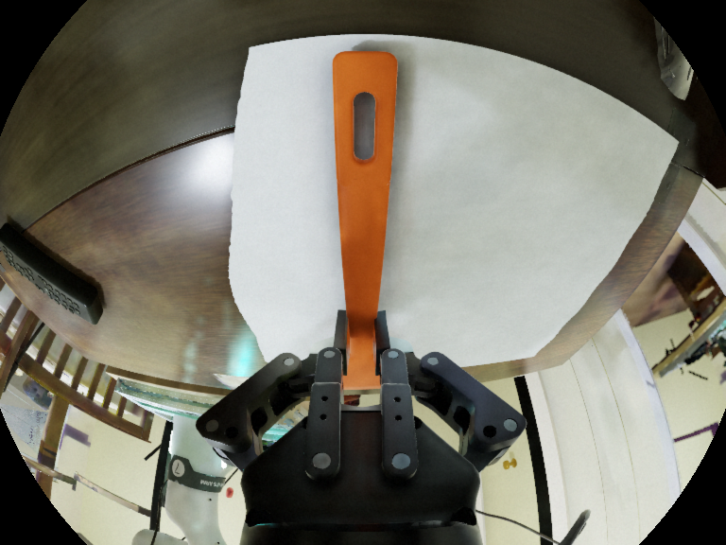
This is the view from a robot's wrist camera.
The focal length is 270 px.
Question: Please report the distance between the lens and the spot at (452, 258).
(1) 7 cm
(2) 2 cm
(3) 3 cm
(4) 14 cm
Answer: (4)

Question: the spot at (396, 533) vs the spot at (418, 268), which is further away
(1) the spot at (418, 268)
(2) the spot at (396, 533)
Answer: (1)

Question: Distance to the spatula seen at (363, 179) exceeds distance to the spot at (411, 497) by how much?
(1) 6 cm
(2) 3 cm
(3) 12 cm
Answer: (2)

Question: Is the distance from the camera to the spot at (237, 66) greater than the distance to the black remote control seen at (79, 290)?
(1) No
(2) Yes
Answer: (1)

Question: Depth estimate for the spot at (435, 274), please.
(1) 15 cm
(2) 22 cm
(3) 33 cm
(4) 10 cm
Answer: (1)

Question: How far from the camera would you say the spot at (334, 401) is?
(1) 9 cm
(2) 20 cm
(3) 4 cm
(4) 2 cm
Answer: (1)

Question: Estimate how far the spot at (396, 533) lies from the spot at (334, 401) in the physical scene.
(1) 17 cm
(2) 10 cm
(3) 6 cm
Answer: (3)

